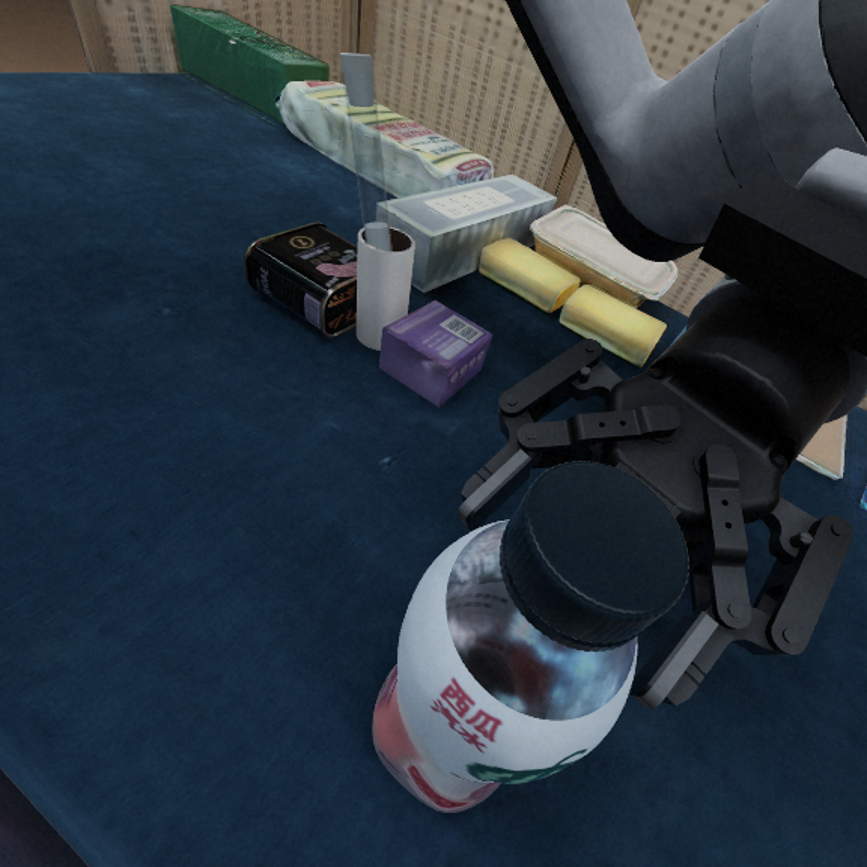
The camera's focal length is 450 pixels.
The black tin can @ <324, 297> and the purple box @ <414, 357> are 9.2cm apart.
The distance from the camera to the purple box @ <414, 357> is 37.3cm.
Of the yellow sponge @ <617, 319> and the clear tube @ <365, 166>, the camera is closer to the clear tube.
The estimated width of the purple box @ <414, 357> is 8.7cm.
